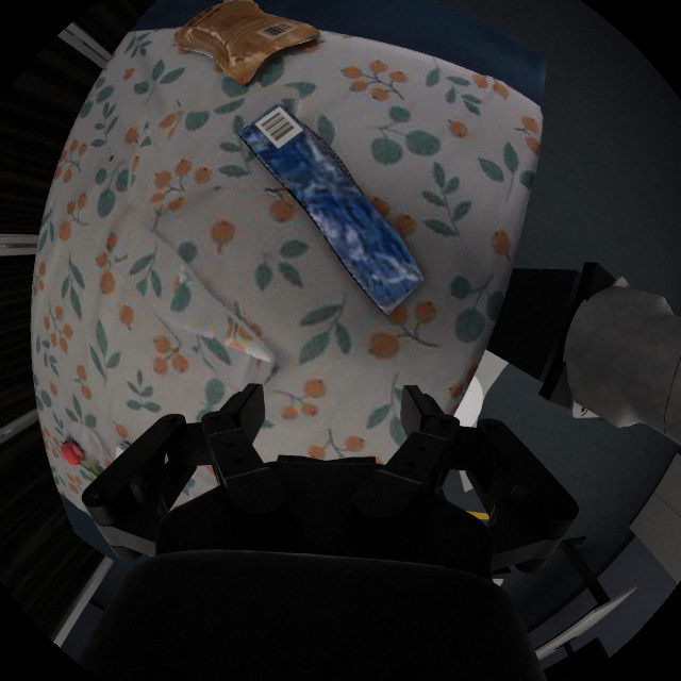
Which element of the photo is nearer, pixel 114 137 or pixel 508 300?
pixel 114 137

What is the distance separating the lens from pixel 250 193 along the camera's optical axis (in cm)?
23.6

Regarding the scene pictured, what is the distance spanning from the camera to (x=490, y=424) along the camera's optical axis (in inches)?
3.76

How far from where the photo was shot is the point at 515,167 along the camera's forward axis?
22.4 centimetres

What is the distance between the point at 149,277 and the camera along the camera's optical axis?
25.3 centimetres

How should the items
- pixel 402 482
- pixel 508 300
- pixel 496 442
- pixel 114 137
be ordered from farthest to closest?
pixel 508 300
pixel 114 137
pixel 496 442
pixel 402 482

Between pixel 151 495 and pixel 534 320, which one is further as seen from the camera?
pixel 534 320

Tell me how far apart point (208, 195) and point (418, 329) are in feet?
0.801

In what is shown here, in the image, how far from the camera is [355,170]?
9.11 inches

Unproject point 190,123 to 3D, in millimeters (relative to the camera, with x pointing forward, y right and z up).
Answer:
(215, -160, 231)

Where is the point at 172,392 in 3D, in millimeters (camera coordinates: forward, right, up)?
(282, -189, -58)

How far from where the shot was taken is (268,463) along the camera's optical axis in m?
0.080

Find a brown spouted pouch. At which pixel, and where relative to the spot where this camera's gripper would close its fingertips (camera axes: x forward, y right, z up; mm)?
[238,33], offset (11, -103, 356)

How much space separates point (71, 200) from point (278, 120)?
0.301 meters

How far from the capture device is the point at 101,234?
0.241 meters

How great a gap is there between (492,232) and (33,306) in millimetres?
628

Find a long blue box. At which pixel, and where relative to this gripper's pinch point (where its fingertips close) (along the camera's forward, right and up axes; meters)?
(326,192), offset (0.065, -0.008, 0.156)

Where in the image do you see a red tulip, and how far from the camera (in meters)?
(73,455), 0.289 meters

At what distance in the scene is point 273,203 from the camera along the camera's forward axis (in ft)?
0.784

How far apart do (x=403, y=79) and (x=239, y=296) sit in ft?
0.934
